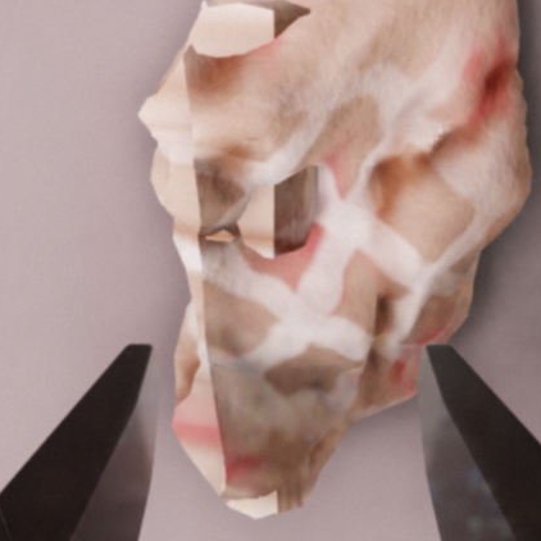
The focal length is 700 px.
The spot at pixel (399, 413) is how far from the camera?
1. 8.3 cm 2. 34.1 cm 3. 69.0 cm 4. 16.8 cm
4
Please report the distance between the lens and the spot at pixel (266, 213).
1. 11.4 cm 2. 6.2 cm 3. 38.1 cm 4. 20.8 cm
1
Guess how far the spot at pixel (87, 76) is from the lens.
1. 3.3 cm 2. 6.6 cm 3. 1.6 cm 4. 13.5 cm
4
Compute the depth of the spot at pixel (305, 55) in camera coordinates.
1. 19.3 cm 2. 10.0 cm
2
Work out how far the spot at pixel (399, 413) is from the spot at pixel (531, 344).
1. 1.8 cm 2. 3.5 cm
2
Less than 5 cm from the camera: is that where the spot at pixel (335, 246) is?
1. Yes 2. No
2
